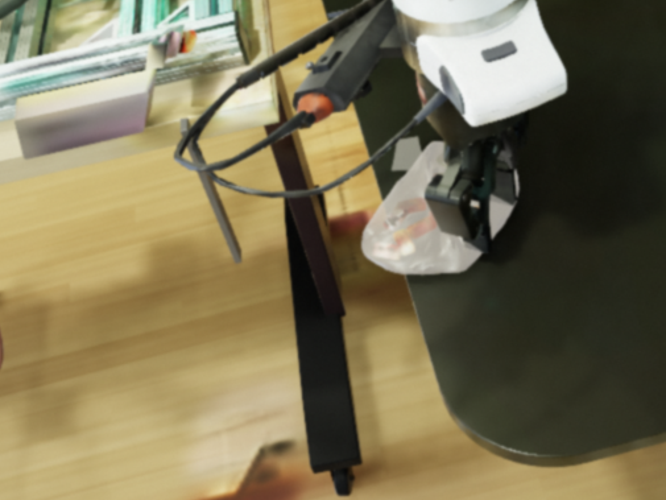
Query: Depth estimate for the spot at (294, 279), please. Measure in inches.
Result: 61
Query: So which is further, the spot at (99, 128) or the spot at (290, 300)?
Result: spot at (290, 300)
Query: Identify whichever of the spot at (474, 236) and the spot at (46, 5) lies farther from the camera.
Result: spot at (46, 5)
